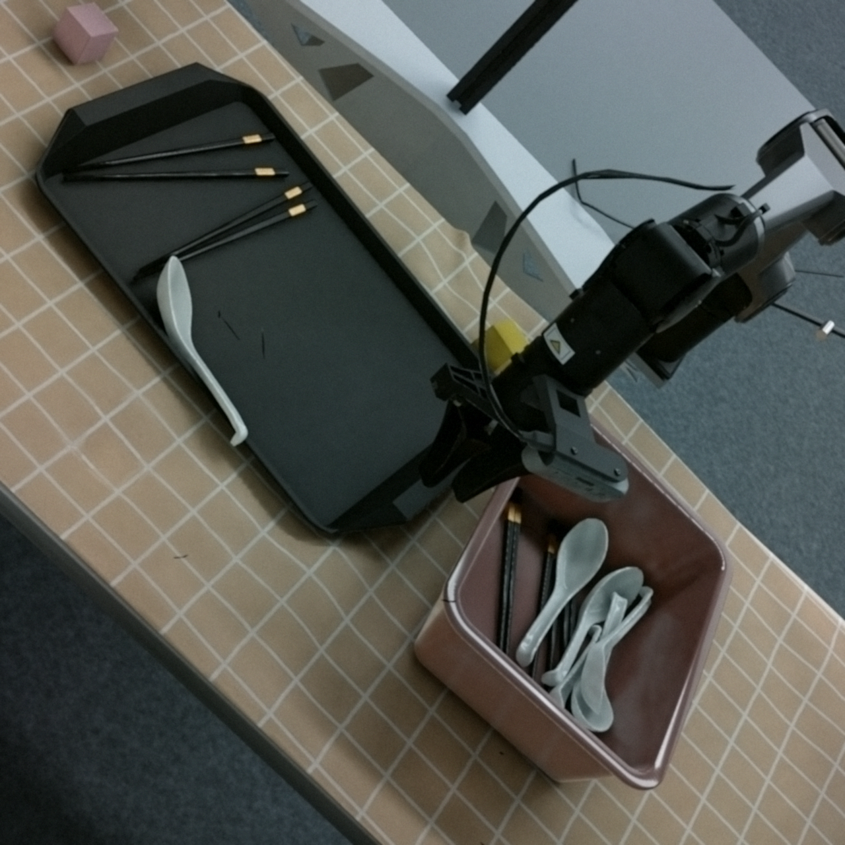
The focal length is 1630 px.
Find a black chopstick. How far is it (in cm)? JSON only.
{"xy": [502, 604], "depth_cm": 134.7}
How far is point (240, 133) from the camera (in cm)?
146.2
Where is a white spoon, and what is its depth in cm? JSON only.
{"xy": [575, 556], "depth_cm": 141.9}
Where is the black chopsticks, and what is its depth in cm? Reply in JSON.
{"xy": [506, 640], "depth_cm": 132.9}
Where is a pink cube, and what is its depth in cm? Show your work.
Location: (92, 38)
Edges: (64, 9), (104, 56)
Span in the image = √((104 - 64)² + (56 - 9)²) = 62 px
Actual span ≈ 5.4 cm
Distance from the camera = focal length × actual span / span in the image = 1630 × 5.4 / 62 = 142.0 cm
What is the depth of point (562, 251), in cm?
166.3
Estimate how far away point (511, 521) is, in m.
1.40
